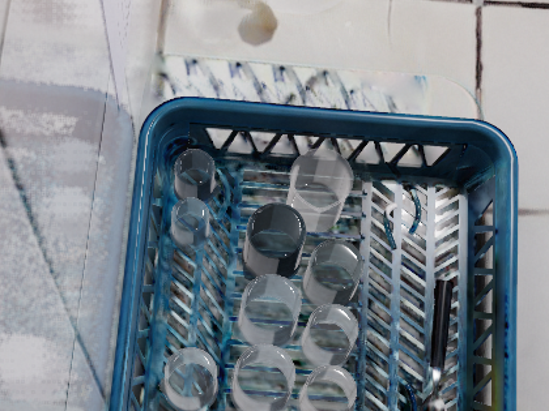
Based on this photo, what's the distance between the clear beaker at (183, 232) and the blue basket at (481, 148) in metres?
A straight line from the clear beaker at (183, 232) to the blue basket at (481, 148) would be 0.251 m long.

Based on this photo, what's the distance between the surface at (166, 316) and the surface at (459, 142) in metres?
A straight line from the surface at (166, 316) to the surface at (459, 142) would be 0.275 m long.

Based on this photo, what's the distance between the surface at (144, 176) and the surface at (428, 379) in metres?
A straight line from the surface at (144, 176) to the surface at (428, 379) would be 0.277 m long.

Based on this photo, what's the distance between the surface at (472, 296) and the surface at (252, 112) in metres?
A straight line from the surface at (472, 296) to the surface at (252, 112) would be 0.233 m long.

Work out how far the blue basket at (481, 148) is from the camera's viewpoint. Give it in metres.
The depth of the blue basket at (481, 148) is 0.977 m.

Can you tell how far the surface at (428, 379) is from the camera in metres?
The distance from the camera to the surface at (428, 379) is 0.963 m.

How far into the scene is the clear beaker at (183, 232), counting from the camera in metres?
The depth of the clear beaker at (183, 232) is 0.951 m.

Quick one: depth of the surface at (166, 316) in metres?
Relative to the camera, the surface at (166, 316) sits at a depth of 0.968 m.

